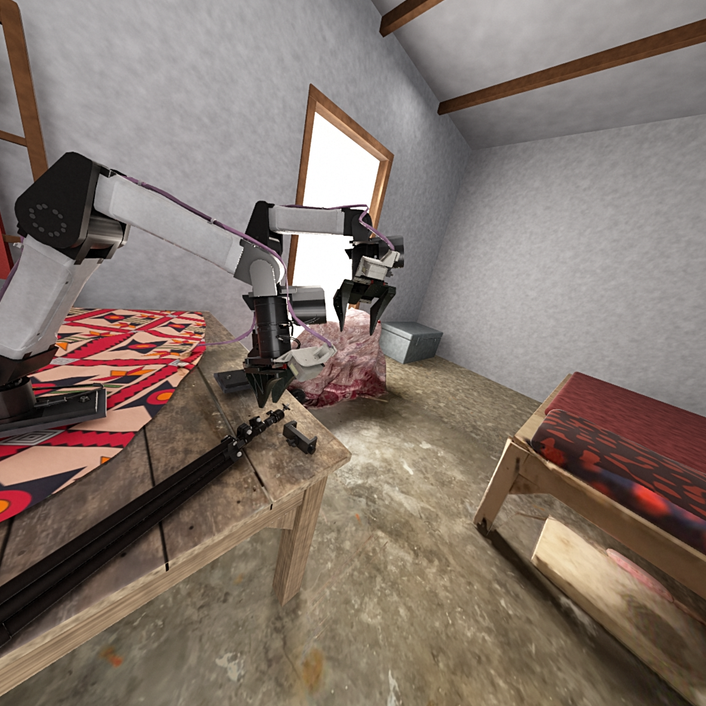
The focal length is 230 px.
Operator: Give me the range from the camera to the black tripod near x=28, y=591.
A) 525 mm
B) 113 mm
C) 1134 mm
D) 243 mm
Robot: D) 243 mm
Operator: I'm trying to figure out if the spot at pixel x=113, y=34 or the spot at pixel x=41, y=298 is closer to the camera. Which?
A) the spot at pixel x=41, y=298
B) the spot at pixel x=113, y=34
Robot: A) the spot at pixel x=41, y=298
Operator: Is it more than 600 mm from the camera to the spot at pixel x=154, y=112?
A) Yes
B) No
Robot: A) Yes
Operator: Quick sanity check: the spot at pixel x=64, y=203 more than 200 mm out from the camera?
A) Yes
B) No
Robot: A) Yes
Operator: Hey, which is nearer the camera, the spot at pixel x=16, y=138 or the spot at pixel x=207, y=277?
A) the spot at pixel x=16, y=138
B) the spot at pixel x=207, y=277
Robot: A) the spot at pixel x=16, y=138
